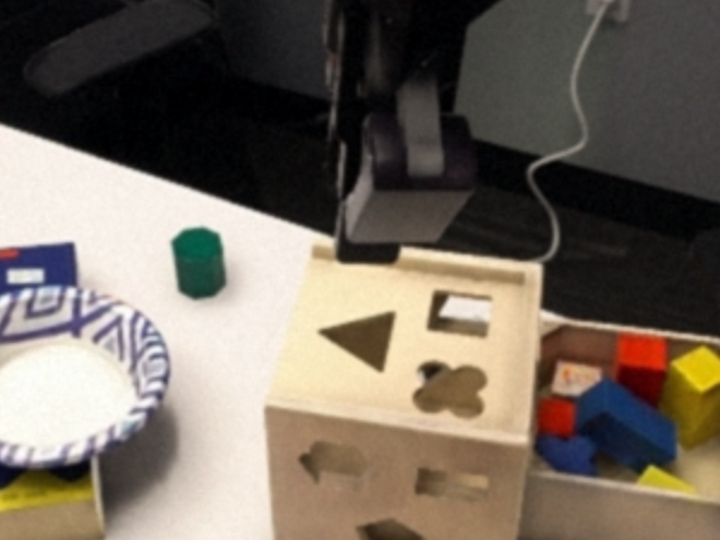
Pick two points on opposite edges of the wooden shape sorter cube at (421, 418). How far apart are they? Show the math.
Physical span ~ 13.7 cm
Edge pixels: (266, 399), (529, 432)
Span in pixels = sqrt((529 - 266)**2 + (432 - 399)**2) = 265 px
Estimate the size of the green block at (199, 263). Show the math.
Physical span ~ 5.2 cm
Edge pixels: (194, 228), (204, 297)
Span in pixels = sqrt((204 - 194)**2 + (297 - 228)**2) = 70 px
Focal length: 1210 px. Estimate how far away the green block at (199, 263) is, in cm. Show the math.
Depth = focal length * physical span / span in pixels = 1210 * 5.2 / 70 = 89.9 cm
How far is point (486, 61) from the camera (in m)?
2.065
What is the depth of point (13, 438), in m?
0.753
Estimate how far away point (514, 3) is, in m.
1.973
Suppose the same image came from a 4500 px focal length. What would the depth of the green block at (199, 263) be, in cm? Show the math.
Depth = focal length * physical span / span in pixels = 4500 * 5.2 / 70 = 334.3 cm
